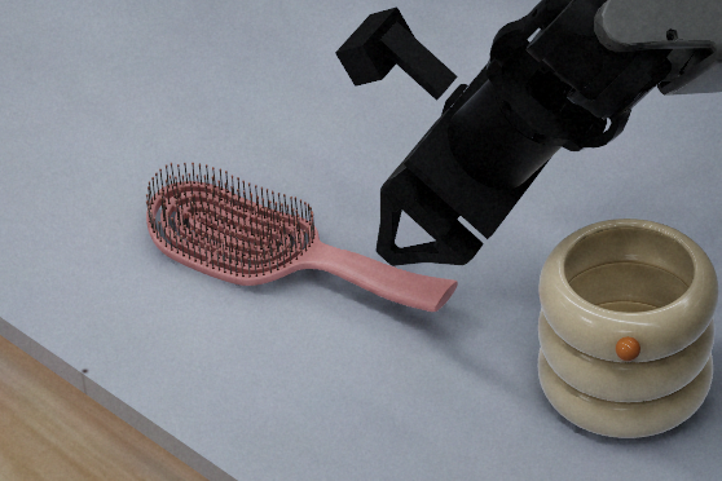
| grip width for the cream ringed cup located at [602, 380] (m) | 0.1 |
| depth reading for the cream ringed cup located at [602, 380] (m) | 1.4 |
